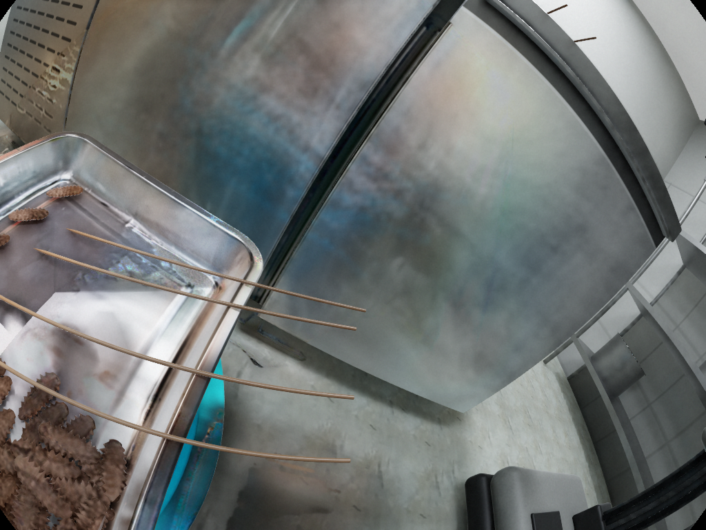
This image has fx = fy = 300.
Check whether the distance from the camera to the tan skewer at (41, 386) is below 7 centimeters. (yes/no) no
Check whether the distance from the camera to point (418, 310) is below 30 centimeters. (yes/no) no
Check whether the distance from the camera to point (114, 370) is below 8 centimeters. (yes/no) no
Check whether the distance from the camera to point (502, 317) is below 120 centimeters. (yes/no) yes
